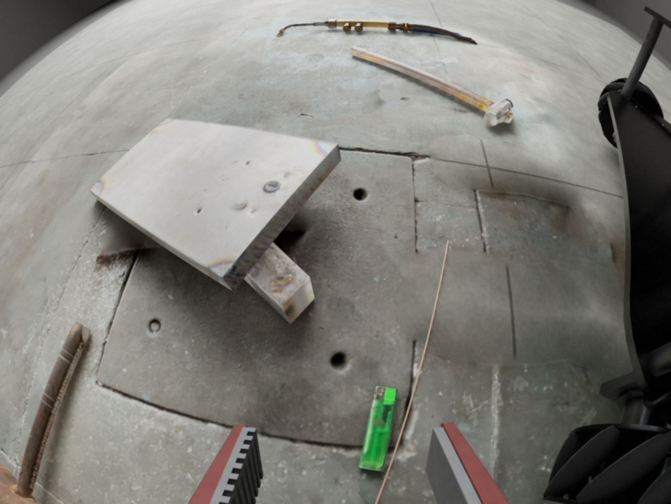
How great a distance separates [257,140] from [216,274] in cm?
20.4

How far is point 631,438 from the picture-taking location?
0.134 metres

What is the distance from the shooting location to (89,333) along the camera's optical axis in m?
0.314

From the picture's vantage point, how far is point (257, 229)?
29.6cm

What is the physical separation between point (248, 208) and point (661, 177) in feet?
1.646

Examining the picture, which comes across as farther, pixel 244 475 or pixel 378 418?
pixel 378 418

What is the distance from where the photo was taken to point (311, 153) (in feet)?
1.162

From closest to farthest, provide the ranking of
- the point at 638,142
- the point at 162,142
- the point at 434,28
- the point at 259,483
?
the point at 259,483 < the point at 638,142 < the point at 162,142 < the point at 434,28

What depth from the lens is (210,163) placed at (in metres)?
0.382

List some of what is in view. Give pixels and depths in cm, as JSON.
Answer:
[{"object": "small support block", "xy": [277, 271], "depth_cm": 30.3}, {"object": "hammer", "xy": [502, 110], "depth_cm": 48.0}, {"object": "green lighter", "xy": [375, 450], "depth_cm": 24.7}, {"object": "brass gas torch", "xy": [404, 25], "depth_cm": 73.2}, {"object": "wooden mallet", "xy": [52, 390], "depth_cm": 24.9}, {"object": "grey metal slab", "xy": [191, 207], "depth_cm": 33.5}]

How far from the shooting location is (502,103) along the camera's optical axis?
0.488m

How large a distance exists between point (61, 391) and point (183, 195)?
29.3 centimetres

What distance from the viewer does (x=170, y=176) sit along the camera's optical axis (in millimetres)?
385

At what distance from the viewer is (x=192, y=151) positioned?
41.1 cm

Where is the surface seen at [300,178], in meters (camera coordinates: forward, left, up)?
(0.330, 0.037, 0.078)

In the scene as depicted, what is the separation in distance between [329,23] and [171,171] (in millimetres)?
685

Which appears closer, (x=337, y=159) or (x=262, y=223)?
(x=262, y=223)

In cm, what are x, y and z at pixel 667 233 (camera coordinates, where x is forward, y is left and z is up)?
(19.7, -33.4, 1.9)
